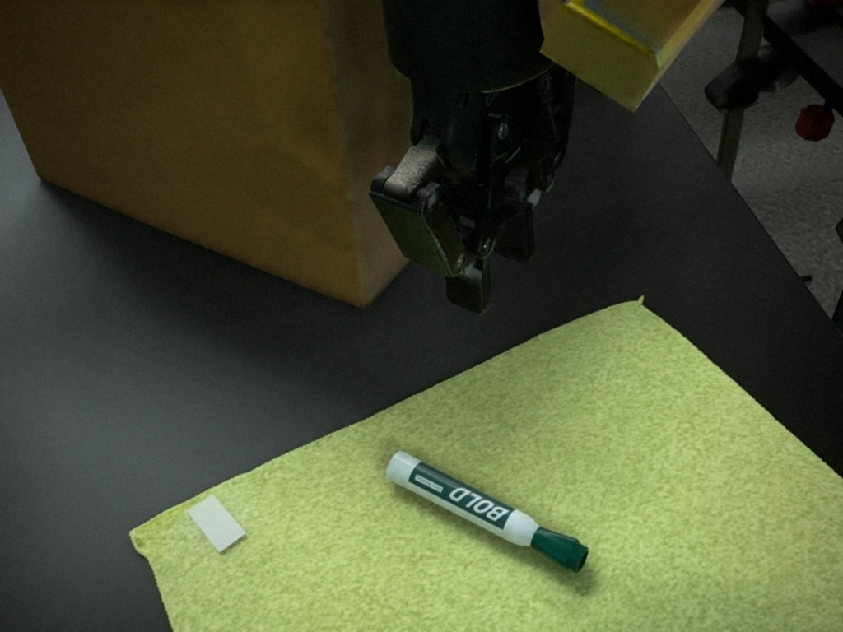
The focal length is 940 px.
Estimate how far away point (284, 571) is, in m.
0.523
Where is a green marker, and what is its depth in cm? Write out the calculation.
Position in the image: (500, 520)
Opposite edges: (389, 462), (533, 535)
Span in the image = √((533 − 389)² + (535 − 462)²) = 161 px
Actual span ≈ 9.4 cm
Depth = focal length × actual span ÷ span in the image = 940 × 9.4 ÷ 161 = 54.9 cm
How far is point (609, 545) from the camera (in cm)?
51.8
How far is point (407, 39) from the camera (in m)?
0.352
